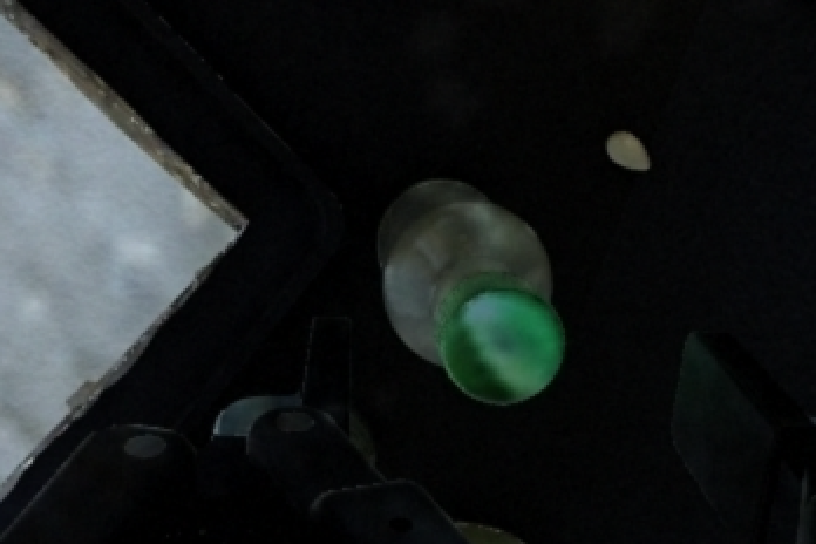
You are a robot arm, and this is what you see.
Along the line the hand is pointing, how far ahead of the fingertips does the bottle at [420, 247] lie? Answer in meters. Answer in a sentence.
Along the gripper's pointing direction, the bottle at [420, 247] lies ahead of the fingertips by 0.085m.
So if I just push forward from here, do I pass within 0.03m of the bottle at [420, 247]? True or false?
True
